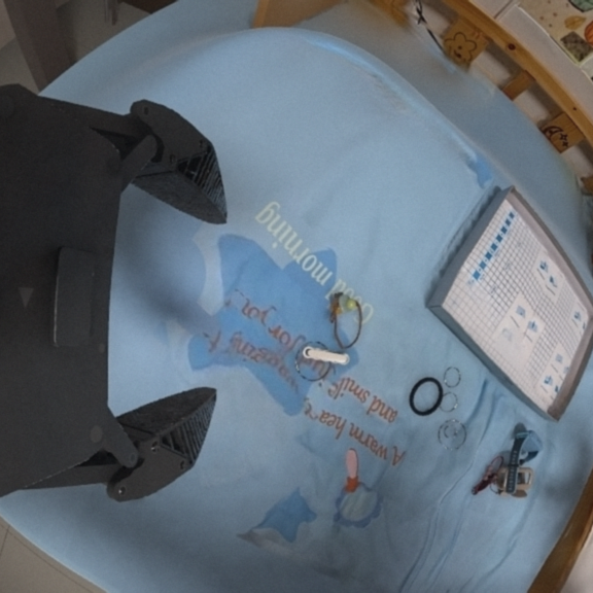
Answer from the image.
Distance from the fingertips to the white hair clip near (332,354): 19.9 cm.
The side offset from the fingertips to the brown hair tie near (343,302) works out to 5.3 cm right.
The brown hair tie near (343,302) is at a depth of 37.4 cm.
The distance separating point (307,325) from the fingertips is 18.2 cm.
